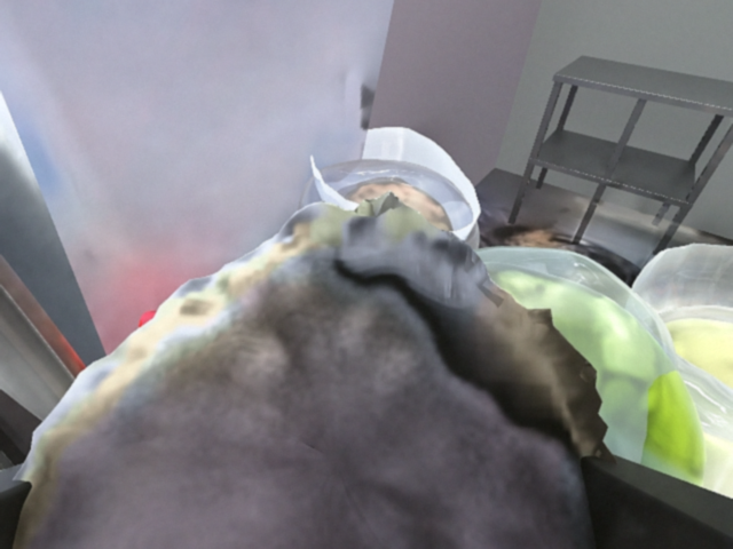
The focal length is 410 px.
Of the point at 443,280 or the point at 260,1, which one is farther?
the point at 260,1

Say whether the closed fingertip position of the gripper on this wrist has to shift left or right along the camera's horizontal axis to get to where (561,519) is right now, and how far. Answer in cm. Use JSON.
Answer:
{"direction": "right", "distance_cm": 3.0}

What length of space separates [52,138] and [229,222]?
0.514ft

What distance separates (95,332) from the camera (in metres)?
0.30

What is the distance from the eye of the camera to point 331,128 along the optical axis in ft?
1.37

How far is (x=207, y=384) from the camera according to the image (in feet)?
0.18

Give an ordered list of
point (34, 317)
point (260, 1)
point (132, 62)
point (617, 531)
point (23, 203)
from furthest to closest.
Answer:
point (260, 1) > point (23, 203) > point (132, 62) > point (34, 317) > point (617, 531)

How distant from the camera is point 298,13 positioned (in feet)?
0.99

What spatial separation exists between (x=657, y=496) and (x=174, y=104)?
0.958ft

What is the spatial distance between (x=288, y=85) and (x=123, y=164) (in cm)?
14.6

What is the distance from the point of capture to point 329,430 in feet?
0.17

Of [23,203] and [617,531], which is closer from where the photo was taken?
[617,531]

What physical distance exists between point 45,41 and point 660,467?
327mm

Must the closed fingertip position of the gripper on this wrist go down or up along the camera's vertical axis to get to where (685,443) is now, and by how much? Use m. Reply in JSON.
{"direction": "down", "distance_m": 0.042}

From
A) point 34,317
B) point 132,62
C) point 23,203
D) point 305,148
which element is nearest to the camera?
point 34,317

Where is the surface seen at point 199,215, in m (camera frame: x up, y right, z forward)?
(0.047, -0.131, 0.325)

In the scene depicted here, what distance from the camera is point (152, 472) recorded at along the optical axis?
0.05 meters

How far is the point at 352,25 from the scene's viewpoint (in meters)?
0.36

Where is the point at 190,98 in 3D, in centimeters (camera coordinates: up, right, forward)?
(11.3, -11.3, 26.5)

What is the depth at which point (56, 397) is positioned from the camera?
243 mm

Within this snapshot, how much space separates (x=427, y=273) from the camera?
0.07 meters

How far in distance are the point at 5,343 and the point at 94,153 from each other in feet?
0.37

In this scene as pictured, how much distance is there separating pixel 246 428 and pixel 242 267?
2.6 cm

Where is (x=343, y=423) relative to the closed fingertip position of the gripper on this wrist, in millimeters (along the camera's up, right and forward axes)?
(14, 2, -15)

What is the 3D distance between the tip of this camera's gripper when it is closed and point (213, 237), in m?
0.32

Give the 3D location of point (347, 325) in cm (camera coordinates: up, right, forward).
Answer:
(-0.8, -0.3, 6.1)

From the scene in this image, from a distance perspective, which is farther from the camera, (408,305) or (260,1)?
(260,1)
